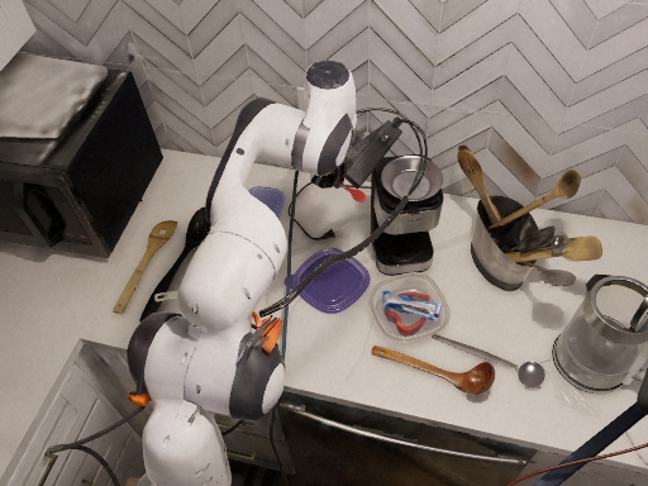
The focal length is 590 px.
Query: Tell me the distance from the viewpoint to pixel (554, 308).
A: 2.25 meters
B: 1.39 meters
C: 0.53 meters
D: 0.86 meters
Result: B: 1.39 meters
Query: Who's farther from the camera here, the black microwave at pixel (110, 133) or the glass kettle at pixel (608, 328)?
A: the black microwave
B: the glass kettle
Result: A: the black microwave
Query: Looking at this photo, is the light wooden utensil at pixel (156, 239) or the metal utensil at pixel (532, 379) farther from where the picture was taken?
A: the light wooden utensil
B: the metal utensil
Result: A: the light wooden utensil
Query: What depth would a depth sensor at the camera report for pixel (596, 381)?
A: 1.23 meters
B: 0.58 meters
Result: A: 1.23 meters
